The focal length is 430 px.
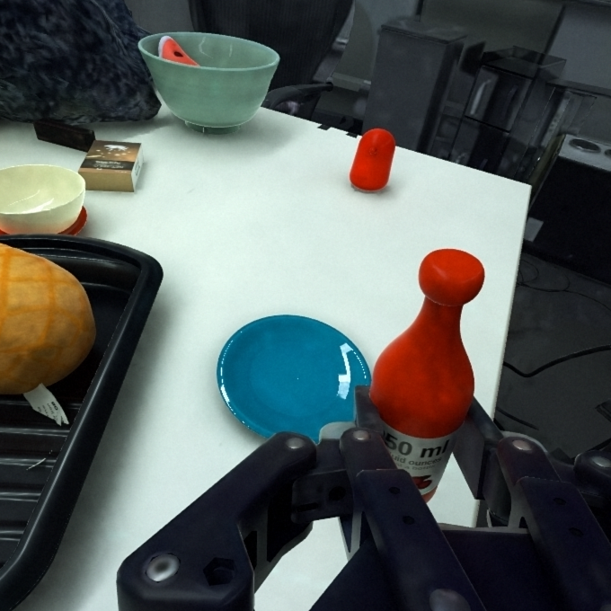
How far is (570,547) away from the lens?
0.248 feet

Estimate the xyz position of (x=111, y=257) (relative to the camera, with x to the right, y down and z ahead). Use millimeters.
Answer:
(-140, -34, 315)

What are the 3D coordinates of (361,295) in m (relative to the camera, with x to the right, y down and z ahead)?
(0.046, -0.008, 0.358)

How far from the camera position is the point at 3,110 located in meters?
0.497

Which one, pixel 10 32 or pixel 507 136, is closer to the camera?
pixel 10 32

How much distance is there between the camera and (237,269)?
364 mm

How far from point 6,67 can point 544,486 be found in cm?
58.3

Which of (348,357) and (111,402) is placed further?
(348,357)

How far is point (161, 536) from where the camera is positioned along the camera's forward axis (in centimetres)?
8.0

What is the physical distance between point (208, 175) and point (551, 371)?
1.345 meters

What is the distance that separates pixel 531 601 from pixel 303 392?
20.4 cm

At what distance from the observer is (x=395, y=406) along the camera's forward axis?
5.28 inches

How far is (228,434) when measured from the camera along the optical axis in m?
0.248

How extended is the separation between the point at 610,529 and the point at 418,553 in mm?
67

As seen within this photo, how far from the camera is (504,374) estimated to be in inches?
53.95

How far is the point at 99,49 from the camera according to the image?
0.481m

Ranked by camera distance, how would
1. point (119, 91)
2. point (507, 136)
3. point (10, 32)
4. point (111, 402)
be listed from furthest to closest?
point (507, 136), point (119, 91), point (10, 32), point (111, 402)
